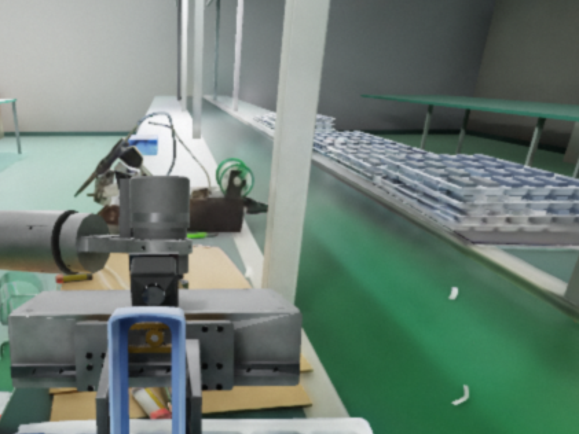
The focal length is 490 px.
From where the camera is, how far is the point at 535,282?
2.903ft

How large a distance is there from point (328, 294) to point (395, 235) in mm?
399

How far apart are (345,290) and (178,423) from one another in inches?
26.89

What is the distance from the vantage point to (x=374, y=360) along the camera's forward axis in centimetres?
63.4

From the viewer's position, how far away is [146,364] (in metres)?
0.253

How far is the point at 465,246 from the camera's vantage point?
1065 mm

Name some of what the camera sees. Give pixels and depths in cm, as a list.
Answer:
- stacked filled trays (490,172): 138.8 cm

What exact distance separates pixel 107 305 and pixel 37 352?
0.162ft

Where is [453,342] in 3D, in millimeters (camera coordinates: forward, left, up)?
(706, -202, -176)

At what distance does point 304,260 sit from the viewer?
977 mm

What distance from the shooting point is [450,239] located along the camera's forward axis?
3.661ft

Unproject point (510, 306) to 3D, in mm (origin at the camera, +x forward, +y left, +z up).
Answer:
(844, -316, -151)

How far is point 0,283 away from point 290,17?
1.597 metres

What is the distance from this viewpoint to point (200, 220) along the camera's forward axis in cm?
100.8

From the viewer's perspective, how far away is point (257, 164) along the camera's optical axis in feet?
6.709
